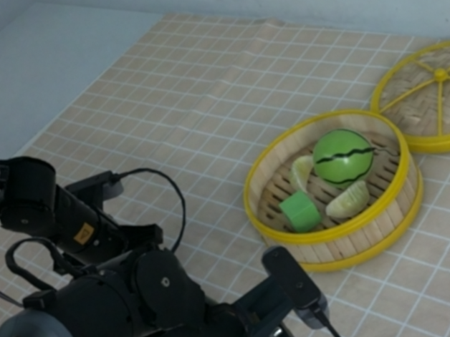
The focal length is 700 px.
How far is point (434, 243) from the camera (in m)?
0.80
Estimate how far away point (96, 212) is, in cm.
82.5
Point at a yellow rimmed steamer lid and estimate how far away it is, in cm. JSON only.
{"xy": [432, 116], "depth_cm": 92.2}
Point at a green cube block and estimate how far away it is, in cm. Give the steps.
Position in the image: (302, 213)
Edge pixels: (290, 196), (312, 228)
Span in the image = √((312 − 290)² + (228 − 196)²) = 39 px
Physical span ≈ 4.7 cm
Distance = focal length × physical span / span in the image = 700 × 4.7 / 39 = 84.4 cm
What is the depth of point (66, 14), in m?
1.78
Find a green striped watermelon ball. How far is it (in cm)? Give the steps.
Position in the image: (355, 157)
Edge pixels: (334, 128), (366, 176)
Span in the image = √((366 − 334)² + (176 − 128)²) = 58 px
Physical span ≈ 7.0 cm
Distance = focal length × physical span / span in the image = 700 × 7.0 / 58 = 84.5 cm
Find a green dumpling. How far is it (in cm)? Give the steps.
Position in the image: (355, 192)
Edge pixels: (333, 216), (366, 188)
Span in the image = √((366 − 333)² + (216 − 188)²) = 43 px
Physical span ≈ 5.2 cm
Distance = focal length × physical span / span in the image = 700 × 5.2 / 43 = 84.7 cm
